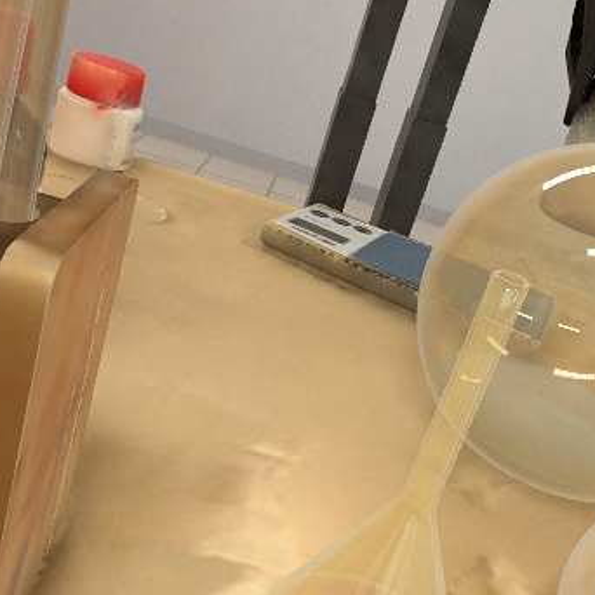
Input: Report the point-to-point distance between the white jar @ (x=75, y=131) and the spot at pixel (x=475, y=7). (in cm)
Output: ~63.0 cm
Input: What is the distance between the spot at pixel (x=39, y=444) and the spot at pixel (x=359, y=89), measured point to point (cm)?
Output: About 86.2 cm apart.
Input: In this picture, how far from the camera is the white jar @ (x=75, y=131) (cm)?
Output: The white jar @ (x=75, y=131) sits about 42.9 cm away.
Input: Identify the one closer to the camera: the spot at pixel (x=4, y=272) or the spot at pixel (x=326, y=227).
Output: The spot at pixel (x=4, y=272) is closest.
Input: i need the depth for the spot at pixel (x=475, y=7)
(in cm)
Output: Its depth is about 89.9 cm.
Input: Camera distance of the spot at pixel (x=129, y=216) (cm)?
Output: About 15.9 cm.
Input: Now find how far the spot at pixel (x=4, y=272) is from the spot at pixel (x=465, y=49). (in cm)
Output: Roughly 89.5 cm in a straight line.
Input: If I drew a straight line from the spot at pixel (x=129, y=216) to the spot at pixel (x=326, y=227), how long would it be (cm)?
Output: Approximately 26.7 cm.
